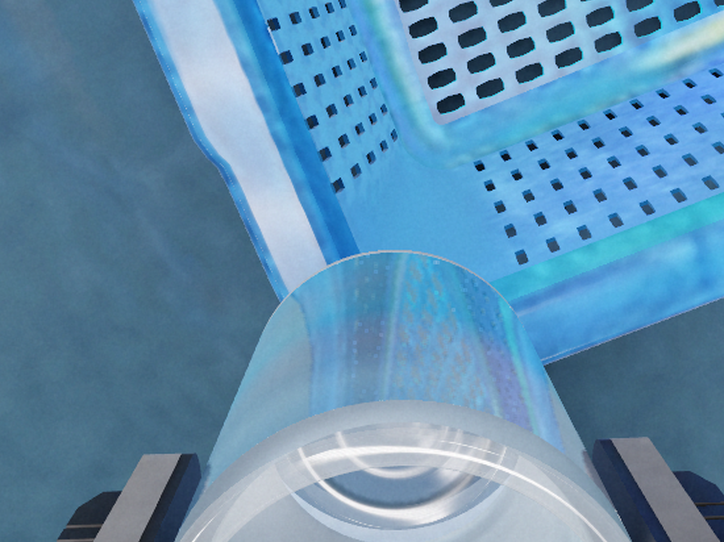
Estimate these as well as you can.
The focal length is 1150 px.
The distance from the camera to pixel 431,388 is 125 millimeters.
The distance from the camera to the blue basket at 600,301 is 245 millimeters.
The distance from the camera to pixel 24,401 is 347 millimeters.
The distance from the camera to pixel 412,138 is 325 millimeters.
